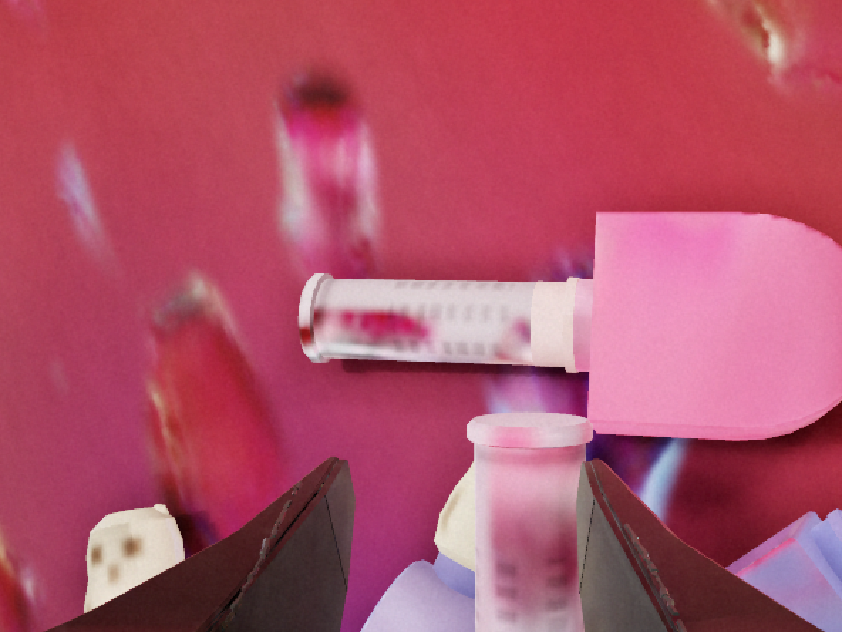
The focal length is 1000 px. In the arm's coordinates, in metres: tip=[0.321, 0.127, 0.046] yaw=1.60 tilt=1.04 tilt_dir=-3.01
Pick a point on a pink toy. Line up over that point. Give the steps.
Pink toy: pixel (741, 356)
Going straight down, the gripper lands at: (505, 466)
Error right in the picture ~ 0.044 m
Error up in the picture ~ 0.028 m
Picture right, in the arm's axes = (cos(yaw), sin(yaw)) = (cos(1.60), sin(1.60)) = (-0.029, 1.000)
Picture up, in the arm's axes = (-sin(yaw), cos(yaw)) = (-1.000, -0.029)
Move = error right * picture right + error up * picture up = 0.044 * (-0.029, 1.000) + 0.028 * (-1.000, -0.029) = (-0.029, 0.043) m
Target = tip + move = (0.321, 0.127) + (-0.029, 0.043) = (0.292, 0.170) m
Distance to move = sqrt((-0.029)**2 + 0.043**2) = 0.052 m
Already lined up (within 0.02 m)? 0.052 >= 0.02, so no
